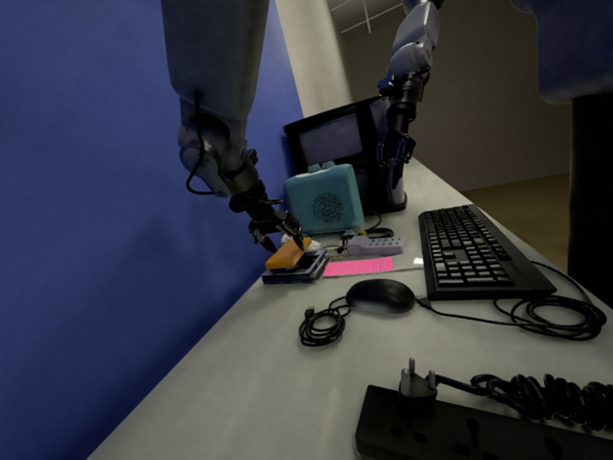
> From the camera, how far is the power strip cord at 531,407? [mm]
186 mm
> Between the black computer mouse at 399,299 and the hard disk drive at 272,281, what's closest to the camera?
the black computer mouse
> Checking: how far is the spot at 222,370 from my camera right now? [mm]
349 mm
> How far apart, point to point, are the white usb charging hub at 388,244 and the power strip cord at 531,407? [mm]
396 mm
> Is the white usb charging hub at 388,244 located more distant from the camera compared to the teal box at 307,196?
nope
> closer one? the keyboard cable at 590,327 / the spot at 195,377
the keyboard cable at 590,327
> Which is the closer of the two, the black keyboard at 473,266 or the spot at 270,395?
the spot at 270,395
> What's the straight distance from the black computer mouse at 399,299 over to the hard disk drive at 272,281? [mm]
307 mm
